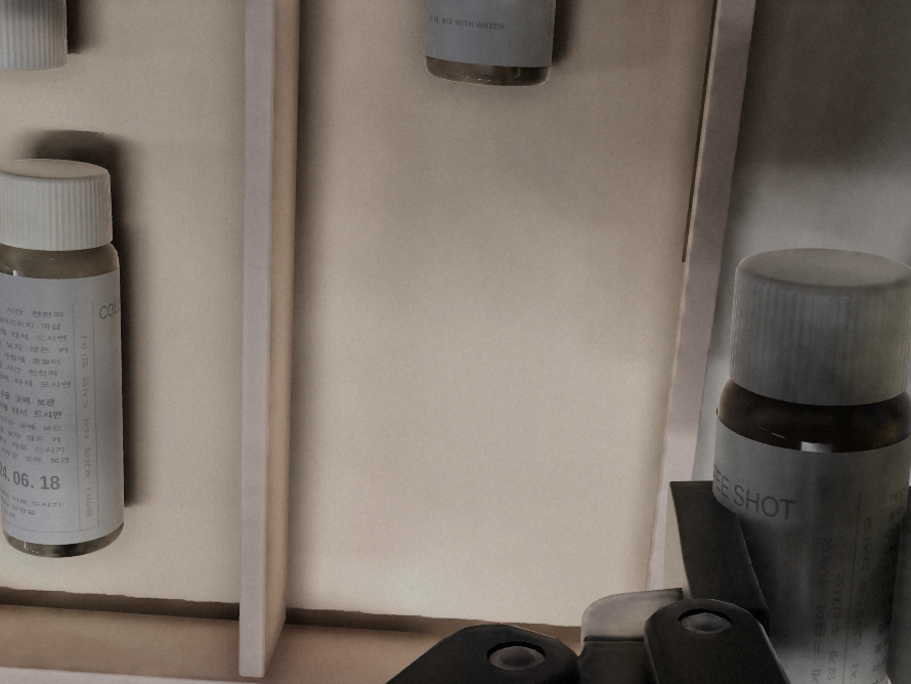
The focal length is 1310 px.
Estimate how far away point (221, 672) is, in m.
0.279
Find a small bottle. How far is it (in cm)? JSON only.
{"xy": [41, 211], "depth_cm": 24.2}
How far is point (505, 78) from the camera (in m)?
0.237
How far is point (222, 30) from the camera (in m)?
0.255
